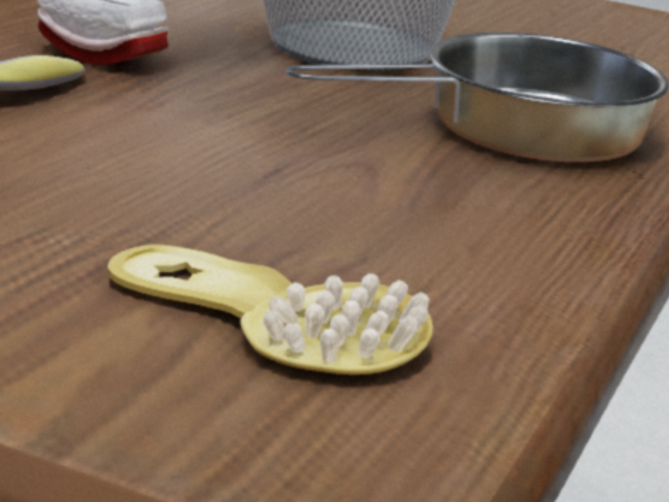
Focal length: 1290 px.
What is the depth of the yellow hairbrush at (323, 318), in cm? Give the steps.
True size ≈ 8.5 cm
Opposite edges: (153, 295), (432, 334)
Apparent size = sqrt((432 - 153)^2 + (334 - 295)^2) = 282 px
Distance = focal length * true size / apparent size = 1290 * 8.5 / 282 = 38.9 cm
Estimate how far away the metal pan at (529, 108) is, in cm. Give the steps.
True size ≈ 12.8 cm
Opposite edges: (348, 65), (651, 115)
Apparent size = sqrt((651 - 348)^2 + (115 - 65)^2) = 307 px
Distance = focal length * true size / apparent size = 1290 * 12.8 / 307 = 53.8 cm
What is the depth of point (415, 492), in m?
0.31
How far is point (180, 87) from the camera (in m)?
0.57
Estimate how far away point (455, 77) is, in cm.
52.9
